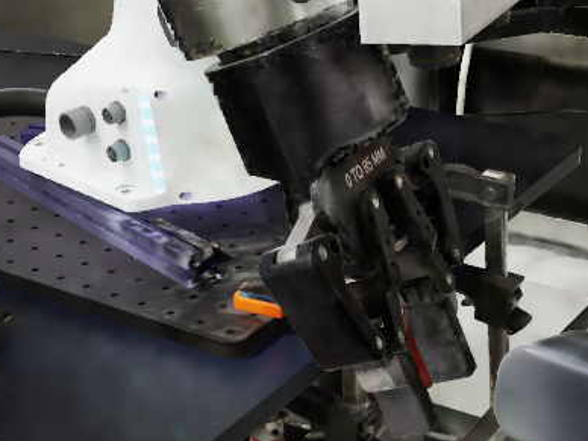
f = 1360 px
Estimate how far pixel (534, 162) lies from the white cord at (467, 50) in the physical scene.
0.660 m.

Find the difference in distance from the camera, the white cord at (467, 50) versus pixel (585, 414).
1.400 m.

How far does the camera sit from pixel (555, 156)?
1.161 m.

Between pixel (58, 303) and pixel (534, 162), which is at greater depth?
Pixel (534, 162).

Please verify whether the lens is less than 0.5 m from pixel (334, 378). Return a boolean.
False

